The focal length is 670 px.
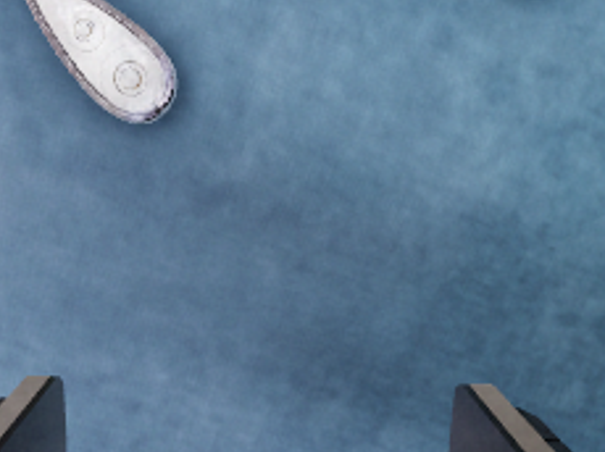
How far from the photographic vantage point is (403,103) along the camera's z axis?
1.009 ft

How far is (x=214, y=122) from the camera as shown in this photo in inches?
11.89

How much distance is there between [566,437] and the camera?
1.107 ft

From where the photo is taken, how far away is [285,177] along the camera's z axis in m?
0.308

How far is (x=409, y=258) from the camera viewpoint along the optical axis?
0.318 meters

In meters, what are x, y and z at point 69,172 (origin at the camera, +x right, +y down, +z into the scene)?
(-0.108, -0.024, 0.300)

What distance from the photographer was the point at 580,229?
32.2 centimetres

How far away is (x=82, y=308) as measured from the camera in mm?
309

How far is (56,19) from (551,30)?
0.692ft

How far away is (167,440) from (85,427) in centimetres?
4.2

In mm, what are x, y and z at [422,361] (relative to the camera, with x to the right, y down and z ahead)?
(57, 67, 326)

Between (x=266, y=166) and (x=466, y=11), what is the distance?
0.352 feet

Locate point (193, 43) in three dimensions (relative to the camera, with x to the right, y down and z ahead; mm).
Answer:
(-49, -79, 297)

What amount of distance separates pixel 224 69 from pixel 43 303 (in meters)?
0.139

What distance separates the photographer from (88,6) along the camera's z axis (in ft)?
0.919

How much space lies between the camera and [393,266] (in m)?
0.318
